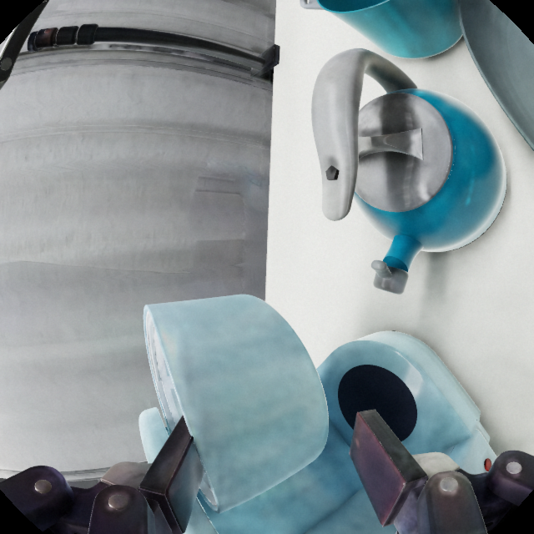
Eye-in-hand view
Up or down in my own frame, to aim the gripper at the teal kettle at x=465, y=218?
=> Up
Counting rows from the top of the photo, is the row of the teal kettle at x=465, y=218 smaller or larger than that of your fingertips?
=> Smaller
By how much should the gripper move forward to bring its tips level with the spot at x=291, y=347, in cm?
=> 1.9 cm
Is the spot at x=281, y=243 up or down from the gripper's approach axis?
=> Up
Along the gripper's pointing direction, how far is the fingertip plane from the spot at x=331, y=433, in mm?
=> 125 mm
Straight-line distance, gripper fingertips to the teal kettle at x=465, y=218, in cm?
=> 13.9 cm
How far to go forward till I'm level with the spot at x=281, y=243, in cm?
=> 24.8 cm
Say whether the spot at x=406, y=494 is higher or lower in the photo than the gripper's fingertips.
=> Lower
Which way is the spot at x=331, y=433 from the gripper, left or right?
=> Right
